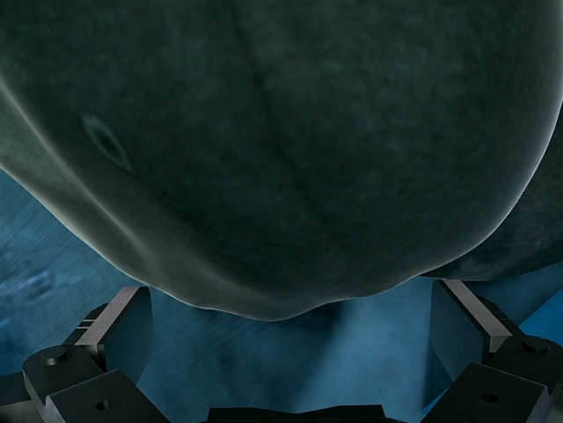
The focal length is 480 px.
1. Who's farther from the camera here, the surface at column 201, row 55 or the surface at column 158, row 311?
The surface at column 158, row 311.
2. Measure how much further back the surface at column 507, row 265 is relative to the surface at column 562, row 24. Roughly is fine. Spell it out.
Eight centimetres.
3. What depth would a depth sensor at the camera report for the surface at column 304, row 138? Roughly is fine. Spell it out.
Eight centimetres.
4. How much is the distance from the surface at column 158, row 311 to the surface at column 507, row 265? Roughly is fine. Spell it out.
Fourteen centimetres.
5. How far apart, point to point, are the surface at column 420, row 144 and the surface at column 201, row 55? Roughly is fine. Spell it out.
Four centimetres.
